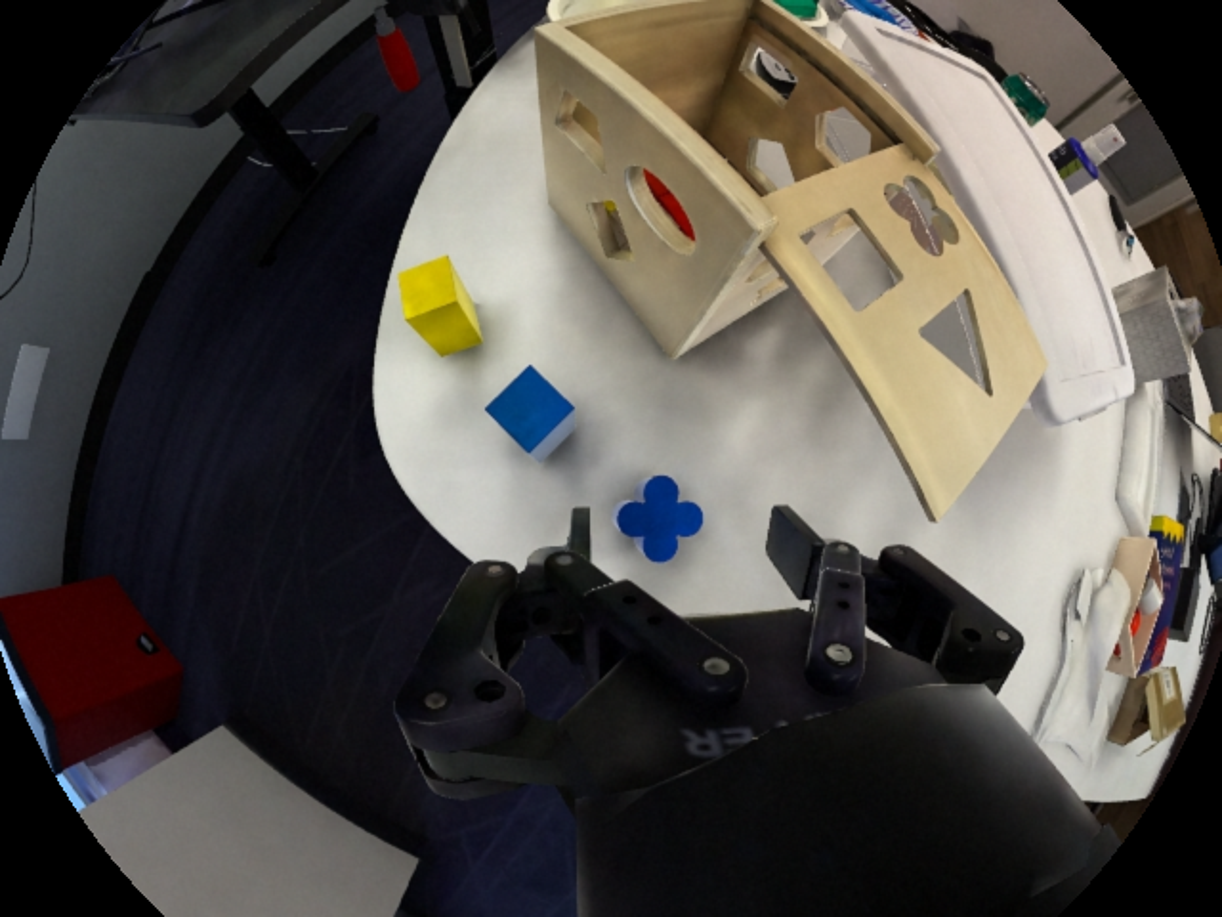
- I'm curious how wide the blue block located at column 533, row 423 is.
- 2.9 cm.
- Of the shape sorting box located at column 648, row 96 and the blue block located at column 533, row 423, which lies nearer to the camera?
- The shape sorting box.
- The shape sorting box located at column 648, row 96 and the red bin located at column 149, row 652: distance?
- 182.8 cm.
